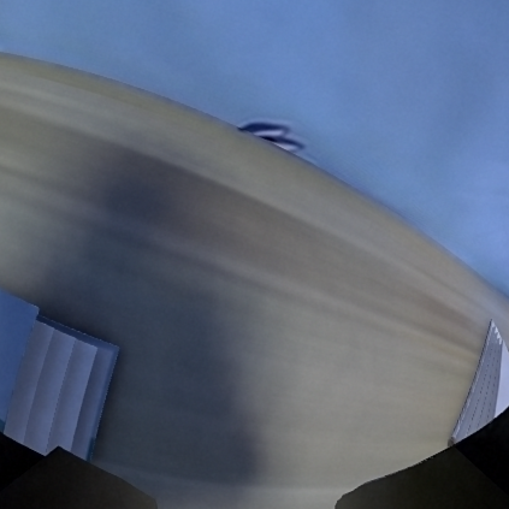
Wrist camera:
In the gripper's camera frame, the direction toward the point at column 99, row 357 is up.
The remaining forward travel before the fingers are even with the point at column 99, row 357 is 3.7 centimeters.
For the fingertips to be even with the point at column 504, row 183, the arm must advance 6.5 centimeters.
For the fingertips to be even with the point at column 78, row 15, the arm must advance 2.5 centimeters.
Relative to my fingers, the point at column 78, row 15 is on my left.
